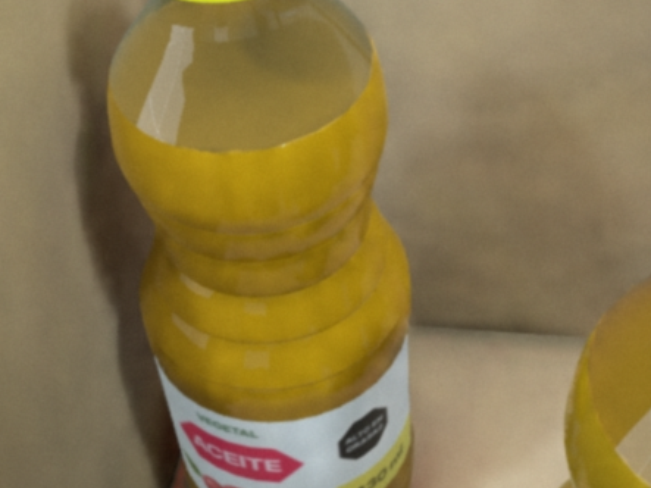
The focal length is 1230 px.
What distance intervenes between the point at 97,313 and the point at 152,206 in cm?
6.1

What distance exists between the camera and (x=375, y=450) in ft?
0.97

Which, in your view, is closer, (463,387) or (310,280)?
(310,280)

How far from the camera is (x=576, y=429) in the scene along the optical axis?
184 millimetres

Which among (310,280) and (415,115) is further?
(415,115)

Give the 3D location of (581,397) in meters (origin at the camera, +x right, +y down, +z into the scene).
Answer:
(0.038, 0.023, 0.183)

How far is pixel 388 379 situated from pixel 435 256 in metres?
0.09

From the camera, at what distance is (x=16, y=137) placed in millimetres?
242

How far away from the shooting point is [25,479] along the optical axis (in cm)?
25.8

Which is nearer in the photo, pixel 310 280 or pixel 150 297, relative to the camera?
pixel 310 280

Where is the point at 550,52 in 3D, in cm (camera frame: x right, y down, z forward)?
(5.6, -4.7, 30.5)

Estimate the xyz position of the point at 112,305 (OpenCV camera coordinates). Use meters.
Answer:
(-0.052, 0.015, 0.300)

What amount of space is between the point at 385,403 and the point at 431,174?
0.08 m

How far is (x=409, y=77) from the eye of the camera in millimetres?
317

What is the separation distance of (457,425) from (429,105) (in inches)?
3.88

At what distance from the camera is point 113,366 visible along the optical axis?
30.4cm

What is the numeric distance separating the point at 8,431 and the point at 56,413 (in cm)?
2.4

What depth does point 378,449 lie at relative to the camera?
297 mm

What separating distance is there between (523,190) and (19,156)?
0.489ft

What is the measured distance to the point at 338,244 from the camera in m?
0.25

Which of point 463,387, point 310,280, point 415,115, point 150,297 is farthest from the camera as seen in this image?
point 463,387

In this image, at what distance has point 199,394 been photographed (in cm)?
27.2

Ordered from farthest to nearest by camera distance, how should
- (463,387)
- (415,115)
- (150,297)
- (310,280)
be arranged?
(463,387)
(415,115)
(150,297)
(310,280)
